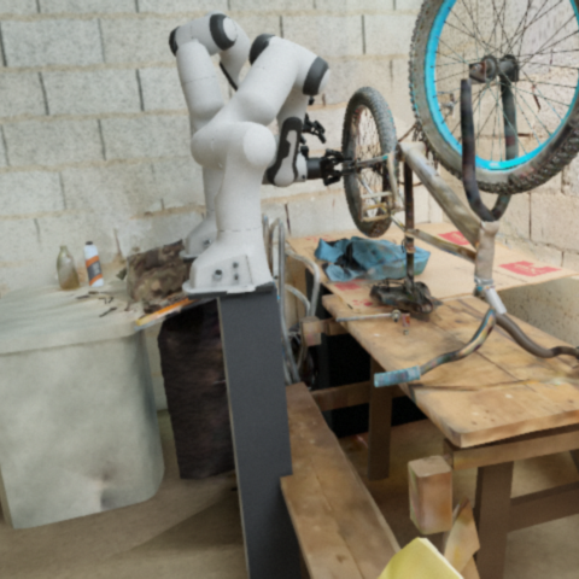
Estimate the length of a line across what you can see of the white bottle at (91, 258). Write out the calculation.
Actual span ≈ 19.5 cm
Endpoints: (88, 241), (96, 285)
Span in pixels = √((96 - 88)² + (285 - 241)²) = 45 px
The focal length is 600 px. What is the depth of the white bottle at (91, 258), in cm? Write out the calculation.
Distance = focal length · actual span / span in pixels = 600 · 19.5 / 45 = 260.0 cm
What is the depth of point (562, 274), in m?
2.062
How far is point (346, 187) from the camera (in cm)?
230.7
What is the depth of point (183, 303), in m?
2.039
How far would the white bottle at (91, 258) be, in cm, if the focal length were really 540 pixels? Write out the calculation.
Distance = focal length · actual span / span in pixels = 540 · 19.5 / 45 = 234.0 cm
